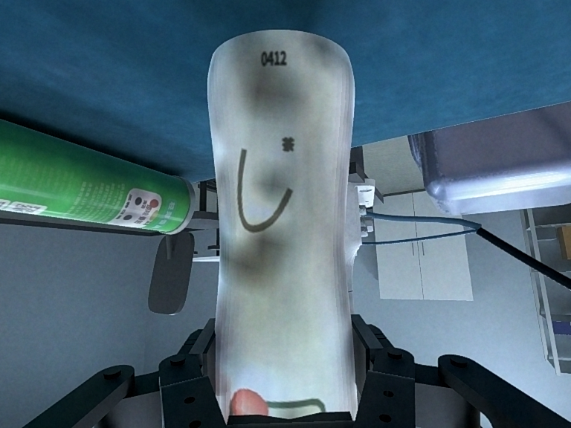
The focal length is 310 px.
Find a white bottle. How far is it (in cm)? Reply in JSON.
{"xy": [264, 243], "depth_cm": 10.8}
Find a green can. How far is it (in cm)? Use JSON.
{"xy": [120, 188], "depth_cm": 27.7}
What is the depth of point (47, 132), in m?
0.25
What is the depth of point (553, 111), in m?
0.36
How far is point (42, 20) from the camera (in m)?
0.14
